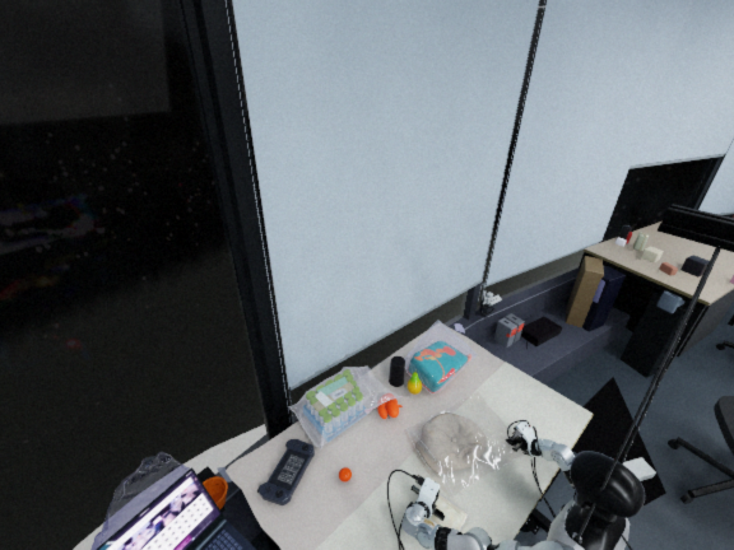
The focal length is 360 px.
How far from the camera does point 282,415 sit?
5.465 feet

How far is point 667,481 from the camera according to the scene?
6.452ft

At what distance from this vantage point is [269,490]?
1.180m

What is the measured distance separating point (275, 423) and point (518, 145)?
1.896m

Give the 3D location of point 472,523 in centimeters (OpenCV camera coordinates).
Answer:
(33.1, 78.0, 111.2)

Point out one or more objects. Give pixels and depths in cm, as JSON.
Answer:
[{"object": "black handheld controller", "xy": [289, 479], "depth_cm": 121.6}, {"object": "clear plastic bag", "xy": [496, 456], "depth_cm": 129.1}]

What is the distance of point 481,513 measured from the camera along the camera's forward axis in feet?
3.729

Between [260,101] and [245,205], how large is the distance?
30.7 centimetres

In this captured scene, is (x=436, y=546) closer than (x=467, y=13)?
Yes

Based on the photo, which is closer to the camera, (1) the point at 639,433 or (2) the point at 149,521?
(2) the point at 149,521

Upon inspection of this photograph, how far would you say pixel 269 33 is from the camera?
981 millimetres

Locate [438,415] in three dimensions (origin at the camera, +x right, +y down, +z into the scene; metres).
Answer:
(0.285, 0.553, 1.401)

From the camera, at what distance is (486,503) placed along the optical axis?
1.163 m

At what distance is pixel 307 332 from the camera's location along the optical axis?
1.538 metres

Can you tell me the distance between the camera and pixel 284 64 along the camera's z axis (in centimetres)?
103.8

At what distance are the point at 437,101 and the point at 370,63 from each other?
0.381 m

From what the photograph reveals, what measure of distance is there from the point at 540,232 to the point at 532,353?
87.1cm

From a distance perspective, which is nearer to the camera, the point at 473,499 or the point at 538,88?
the point at 473,499
